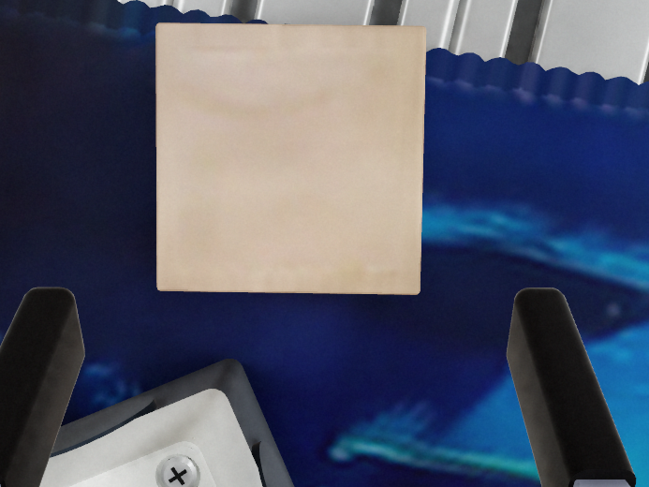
Which is more close to camera, pixel (190, 273) or pixel (251, 318)? Format: JSON
Answer:
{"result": "pixel (190, 273)"}
distance from camera to pixel (175, 125) (cm)? Format: JSON
Answer:
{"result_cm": 19.1}
Tell me how far into the scene pixel (15, 243) sits, measured from the camera. Measure in cm. Format: JSON
Answer:
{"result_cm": 25.2}
Find the distance between pixel (593, 426) and the camera. Measure in cm. Format: JSON
Answer:
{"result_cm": 13.6}
How long would a straight line from pixel (611, 273) to pixel (175, 125) be (cm)? Format: JSON
Answer:
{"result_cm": 13.4}
I'd like the distance from the camera to pixel (611, 273). Measure in cm. Format: JSON
Answer:
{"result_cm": 25.2}
pixel (157, 21) further than 12 centimetres from cam
Format: JSON
Answer:
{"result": true}
